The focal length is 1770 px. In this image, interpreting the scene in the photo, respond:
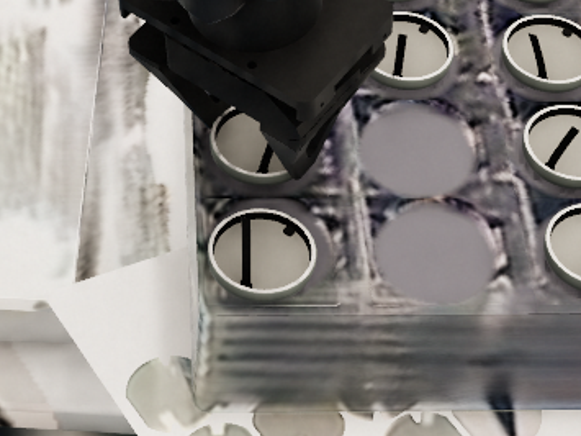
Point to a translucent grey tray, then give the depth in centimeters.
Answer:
(228, 335), 77.5 centimeters

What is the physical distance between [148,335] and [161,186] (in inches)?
14.05

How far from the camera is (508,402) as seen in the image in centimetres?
82.9

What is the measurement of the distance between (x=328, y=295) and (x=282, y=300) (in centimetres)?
2.1

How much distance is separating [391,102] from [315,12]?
0.439 feet

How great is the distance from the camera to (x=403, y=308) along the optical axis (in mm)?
774

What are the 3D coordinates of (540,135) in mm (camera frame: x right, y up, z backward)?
(119, 39, -844)

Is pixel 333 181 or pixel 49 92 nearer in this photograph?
pixel 333 181

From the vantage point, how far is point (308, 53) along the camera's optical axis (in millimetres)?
726

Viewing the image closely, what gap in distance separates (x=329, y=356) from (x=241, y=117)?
125mm

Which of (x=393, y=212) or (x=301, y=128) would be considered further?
(x=393, y=212)

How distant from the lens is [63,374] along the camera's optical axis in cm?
115.2

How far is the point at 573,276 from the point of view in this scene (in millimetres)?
785

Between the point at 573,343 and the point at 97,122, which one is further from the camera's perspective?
the point at 97,122

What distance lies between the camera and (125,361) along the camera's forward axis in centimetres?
83.4

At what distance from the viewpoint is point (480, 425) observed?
827mm

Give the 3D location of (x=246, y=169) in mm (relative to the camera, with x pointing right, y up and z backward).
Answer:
(-20, 22, -816)

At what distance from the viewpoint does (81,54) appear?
1247 mm
